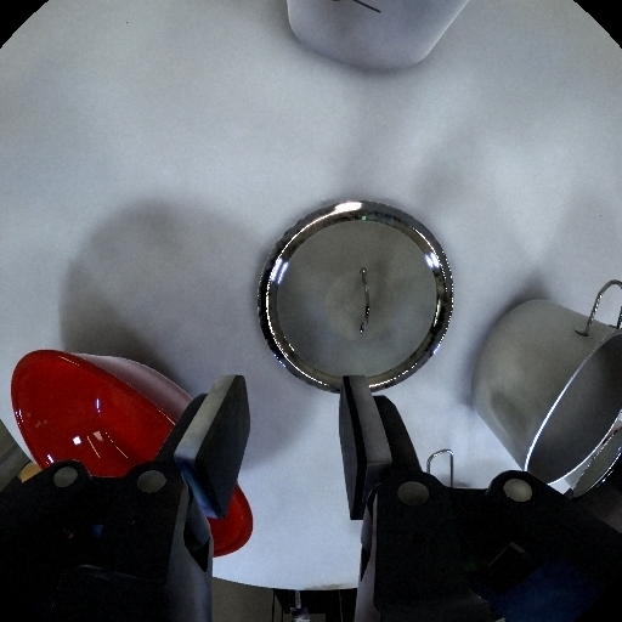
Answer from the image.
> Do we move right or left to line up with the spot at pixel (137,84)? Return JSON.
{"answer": "left"}
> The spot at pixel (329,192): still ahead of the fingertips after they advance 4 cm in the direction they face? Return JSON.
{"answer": true}
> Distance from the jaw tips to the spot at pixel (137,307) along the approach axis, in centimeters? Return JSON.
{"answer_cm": 5.9}
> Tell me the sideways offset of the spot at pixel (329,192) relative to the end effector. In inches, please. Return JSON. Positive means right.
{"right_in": 0.5}
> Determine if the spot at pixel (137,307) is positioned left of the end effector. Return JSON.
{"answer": true}
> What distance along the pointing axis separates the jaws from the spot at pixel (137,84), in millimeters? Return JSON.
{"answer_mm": 60}
